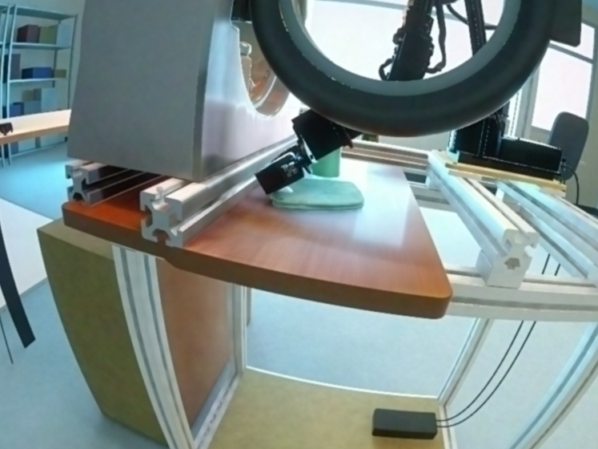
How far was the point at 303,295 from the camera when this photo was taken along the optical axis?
0.227m

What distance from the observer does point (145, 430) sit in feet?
2.252

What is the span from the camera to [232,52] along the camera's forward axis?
0.846 ft

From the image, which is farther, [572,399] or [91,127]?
[572,399]

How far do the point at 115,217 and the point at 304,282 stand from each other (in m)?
0.183

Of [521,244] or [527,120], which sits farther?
[527,120]

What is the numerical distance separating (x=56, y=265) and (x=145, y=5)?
0.537 meters

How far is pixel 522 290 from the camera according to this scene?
252 mm

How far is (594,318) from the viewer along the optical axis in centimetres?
24.4

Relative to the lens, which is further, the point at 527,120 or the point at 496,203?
the point at 527,120

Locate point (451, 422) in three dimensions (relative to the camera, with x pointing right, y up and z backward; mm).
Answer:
(393, -546, -705)

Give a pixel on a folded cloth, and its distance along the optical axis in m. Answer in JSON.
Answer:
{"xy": [282, 198], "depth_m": 0.337}

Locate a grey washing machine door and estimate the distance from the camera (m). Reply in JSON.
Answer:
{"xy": [429, 36], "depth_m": 0.194}

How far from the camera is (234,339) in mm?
818

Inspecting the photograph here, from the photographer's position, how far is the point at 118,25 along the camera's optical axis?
22.0 centimetres

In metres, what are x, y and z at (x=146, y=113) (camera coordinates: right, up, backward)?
(-0.130, 0.089, -0.243)

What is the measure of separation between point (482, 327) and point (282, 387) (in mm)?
531

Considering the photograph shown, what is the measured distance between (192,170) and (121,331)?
44.7 centimetres

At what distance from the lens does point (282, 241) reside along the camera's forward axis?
0.268 metres
